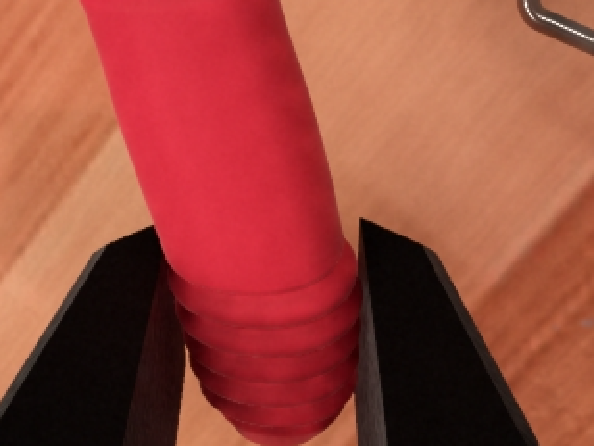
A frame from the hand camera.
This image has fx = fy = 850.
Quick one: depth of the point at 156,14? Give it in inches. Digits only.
2.8
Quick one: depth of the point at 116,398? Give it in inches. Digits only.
3.1
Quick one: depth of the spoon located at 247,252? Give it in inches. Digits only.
3.4
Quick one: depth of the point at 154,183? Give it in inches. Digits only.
3.3
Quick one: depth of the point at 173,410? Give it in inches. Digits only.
4.2
